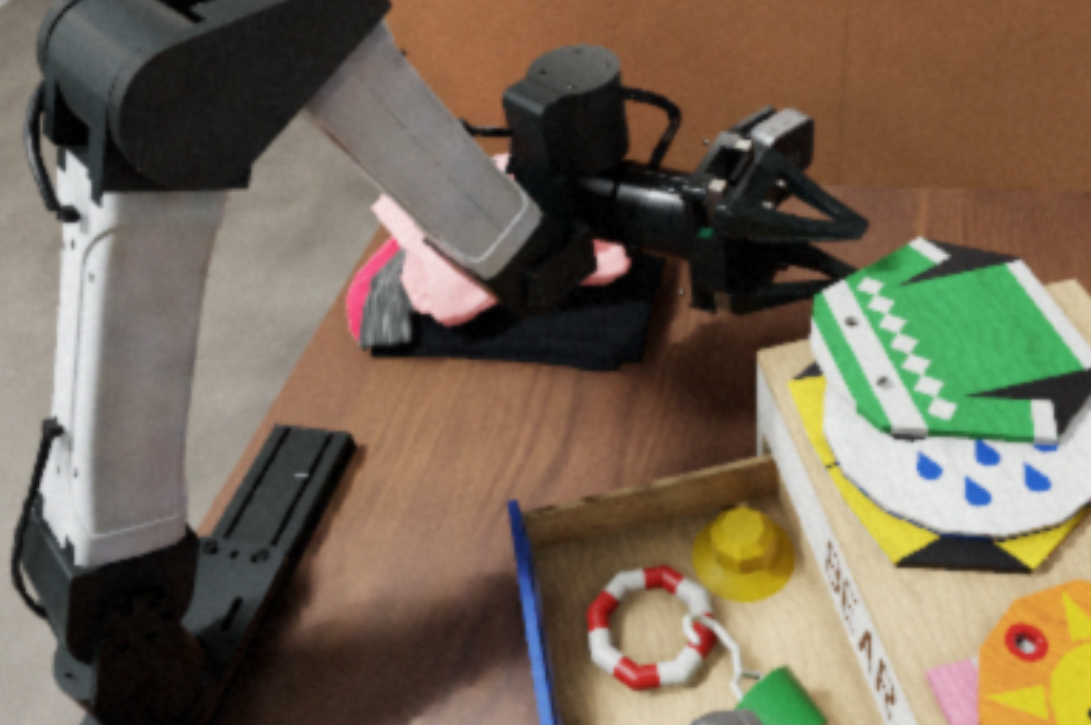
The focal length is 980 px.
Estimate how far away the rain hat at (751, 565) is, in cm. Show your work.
Physical size ≈ 5.6 cm
Edge pixels: (708, 522), (776, 590)
Apparent size = √((776 − 708)² + (590 − 522)²) = 96 px
Depth = focal length × physical size ÷ apparent size = 980 × 5.6 ÷ 96 = 57.2 cm
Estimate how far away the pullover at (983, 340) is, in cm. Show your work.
Physical size ≈ 14.4 cm
Edge pixels: (811, 328), (1090, 349)
Apparent size = √((1090 − 811)² + (349 − 328)²) = 280 px
Depth = focal length × physical size ÷ apparent size = 980 × 14.4 ÷ 280 = 50.4 cm
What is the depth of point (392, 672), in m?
0.59
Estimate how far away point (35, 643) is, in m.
1.48
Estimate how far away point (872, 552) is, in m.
0.46
